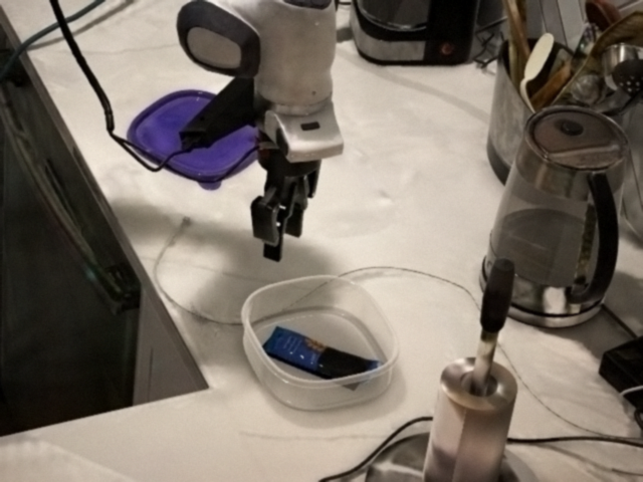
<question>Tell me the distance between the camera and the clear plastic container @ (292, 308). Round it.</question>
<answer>2.6 metres</answer>
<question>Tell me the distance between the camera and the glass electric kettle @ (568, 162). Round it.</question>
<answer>2.5 metres</answer>
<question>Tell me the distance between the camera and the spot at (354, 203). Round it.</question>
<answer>2.8 metres</answer>
